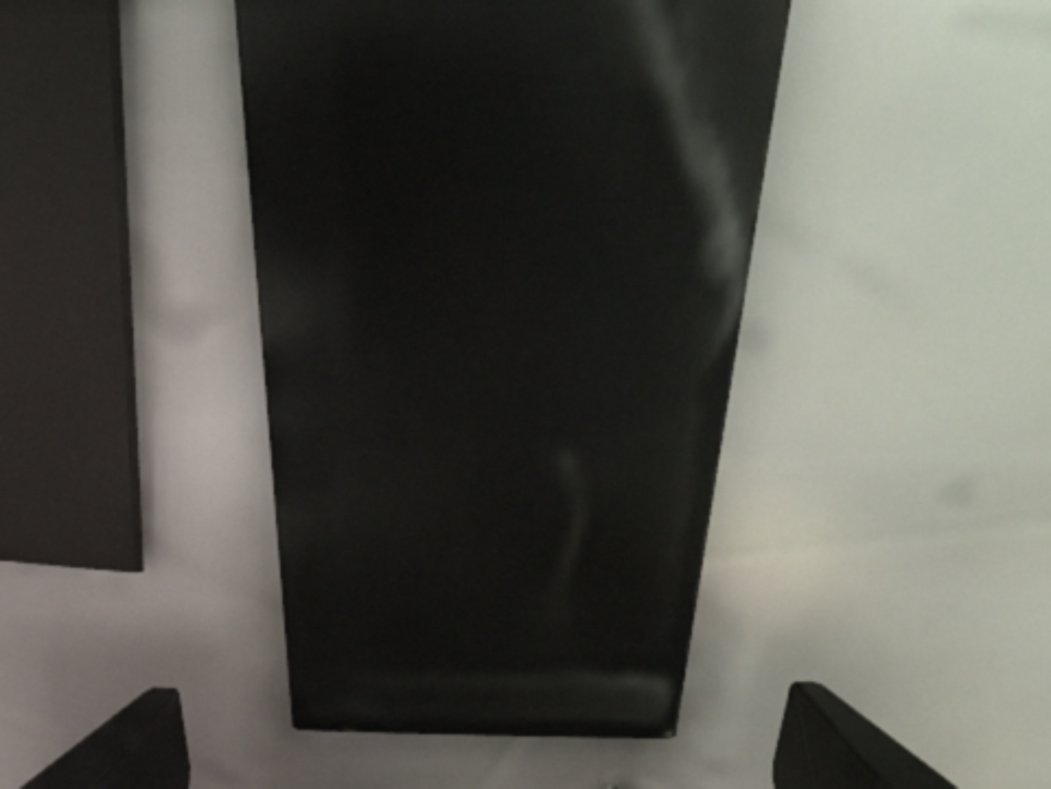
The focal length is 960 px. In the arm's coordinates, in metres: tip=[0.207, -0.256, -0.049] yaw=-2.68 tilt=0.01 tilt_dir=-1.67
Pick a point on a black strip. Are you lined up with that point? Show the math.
Black strip: at (598, 150)
Spot straight below the gripper: (482, 672)
Error right in the picture ≈ 0.009 m
Error up in the picture ≈ 0.063 m
Picture right, in the arm's axes = (cos(yaw), sin(yaw)) = (cos(-2.68), sin(-2.68)) = (-0.895, -0.445)
Picture up, in the arm's axes = (-sin(yaw), cos(yaw)) = (0.445, -0.895)
Move = error right * picture right + error up * picture up = 0.009 * (-0.895, -0.445) + 0.063 * (0.445, -0.895) = (0.020, -0.060) m
New position = tip + move = (0.207, -0.256) + (0.020, -0.060) = (0.227, -0.316) m
Distance to move = sqrt(0.020^2 + (-0.060)^2) = 0.063 m
Lined up (within 0.02 m)? 0.063 >= 0.02, so no
